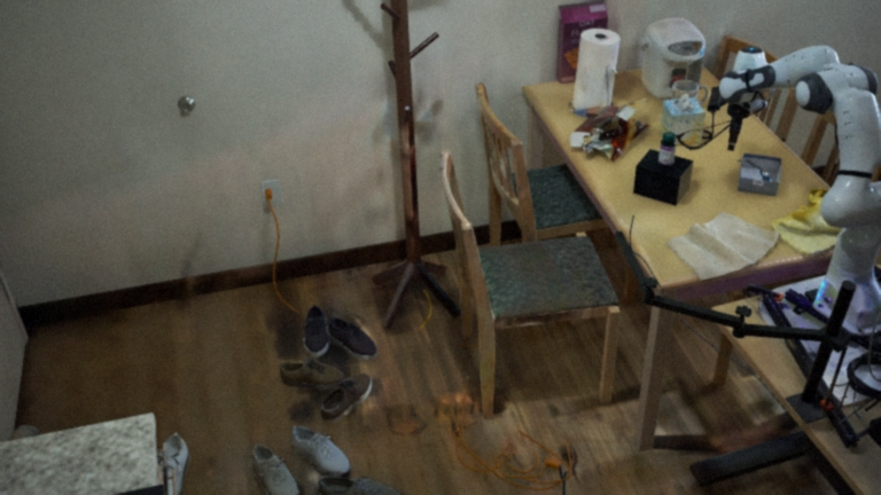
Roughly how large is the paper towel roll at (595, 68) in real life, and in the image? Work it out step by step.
Physical size ≈ 31.2 cm
Endpoints: (589, 113), (601, 28)
Size in the image = √((601 - 589)² + (113 - 28)²) = 86 px
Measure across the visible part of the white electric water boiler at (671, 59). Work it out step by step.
Physical size ≈ 23.1 cm
Endpoints: (643, 59), (703, 59)
Size in the image = 703 - 643 = 60 px
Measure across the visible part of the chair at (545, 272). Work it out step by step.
Physical size ≈ 55.7 cm
Endpoints: (459, 285), (602, 265)
Size in the image = √((602 - 459)² + (285 - 265)²) = 144 px
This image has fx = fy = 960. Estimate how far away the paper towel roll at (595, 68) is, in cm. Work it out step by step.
Depth = focal length × physical size / size in the image = 960 × 31.2 / 86 = 348.3 cm
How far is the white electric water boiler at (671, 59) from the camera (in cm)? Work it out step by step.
Depth = focal length × physical size / size in the image = 960 × 23.1 / 60 = 369.6 cm
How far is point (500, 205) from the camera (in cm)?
401.0
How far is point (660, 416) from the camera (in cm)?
345.4
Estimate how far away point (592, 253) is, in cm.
346.2
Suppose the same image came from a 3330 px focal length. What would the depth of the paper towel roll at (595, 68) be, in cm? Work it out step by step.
Depth = focal length × physical size / size in the image = 3330 × 31.2 / 86 = 1208.1 cm
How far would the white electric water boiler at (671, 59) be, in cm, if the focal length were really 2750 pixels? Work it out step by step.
Depth = focal length × physical size / size in the image = 2750 × 23.1 / 60 = 1058.8 cm
